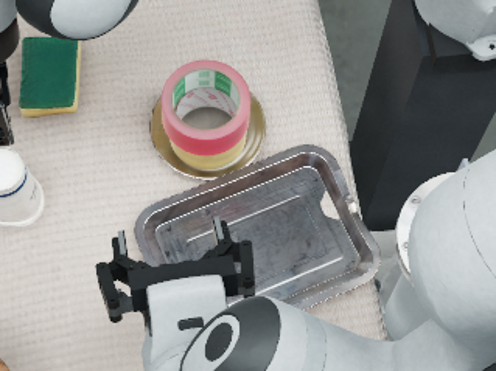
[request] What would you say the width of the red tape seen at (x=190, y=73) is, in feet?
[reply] 0.3 feet
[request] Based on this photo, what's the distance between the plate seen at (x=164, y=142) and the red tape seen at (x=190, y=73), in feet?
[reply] 0.4 feet
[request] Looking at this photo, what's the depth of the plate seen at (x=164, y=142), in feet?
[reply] 4.8 feet
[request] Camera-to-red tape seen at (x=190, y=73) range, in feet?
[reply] 4.6 feet
